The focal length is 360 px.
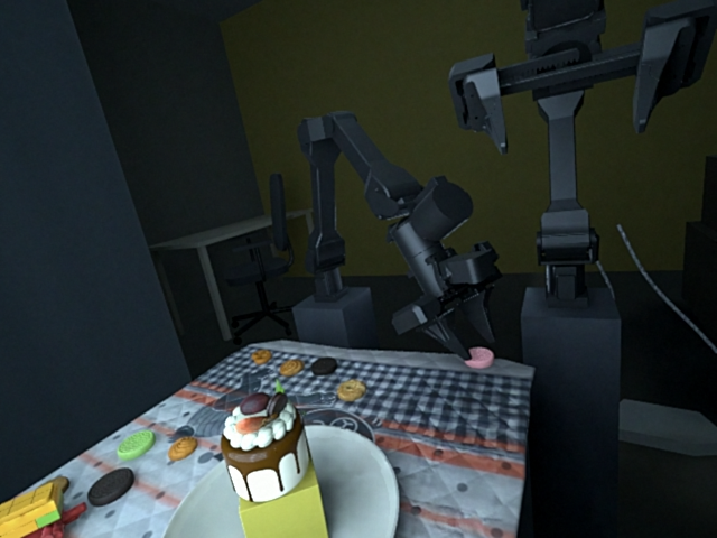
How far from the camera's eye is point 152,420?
19.92 inches

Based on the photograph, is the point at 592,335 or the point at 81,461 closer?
the point at 81,461

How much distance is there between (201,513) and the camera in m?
0.325

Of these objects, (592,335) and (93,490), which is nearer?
(93,490)

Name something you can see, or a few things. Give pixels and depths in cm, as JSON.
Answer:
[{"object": "chocolate drip cake", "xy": [270, 430], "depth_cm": 26.1}, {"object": "orange cookie", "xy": [177, 451], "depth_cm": 42.1}, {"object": "pink round disc", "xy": [480, 361], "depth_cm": 49.0}, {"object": "green round disc", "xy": [124, 451], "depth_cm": 43.6}, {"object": "ring-shaped cookie", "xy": [352, 389], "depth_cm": 47.9}, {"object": "dark chocolate cookie", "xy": [112, 484], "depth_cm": 38.6}]

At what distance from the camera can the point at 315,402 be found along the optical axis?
1.578 feet

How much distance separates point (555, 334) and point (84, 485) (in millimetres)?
677

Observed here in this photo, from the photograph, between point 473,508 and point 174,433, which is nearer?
point 473,508

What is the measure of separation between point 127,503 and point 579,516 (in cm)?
76.2

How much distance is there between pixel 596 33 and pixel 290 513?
17.57 inches

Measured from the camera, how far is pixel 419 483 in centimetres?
33.3

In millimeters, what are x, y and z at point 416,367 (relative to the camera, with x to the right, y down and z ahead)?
(83, 141, 522)

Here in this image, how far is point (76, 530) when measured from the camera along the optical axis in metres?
0.349

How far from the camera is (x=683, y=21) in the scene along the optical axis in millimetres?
251

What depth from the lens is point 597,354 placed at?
585mm

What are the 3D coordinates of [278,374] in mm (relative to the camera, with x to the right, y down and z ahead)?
(-125, 166, 568)

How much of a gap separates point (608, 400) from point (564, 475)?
0.616ft

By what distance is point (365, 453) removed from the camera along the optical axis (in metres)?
0.353
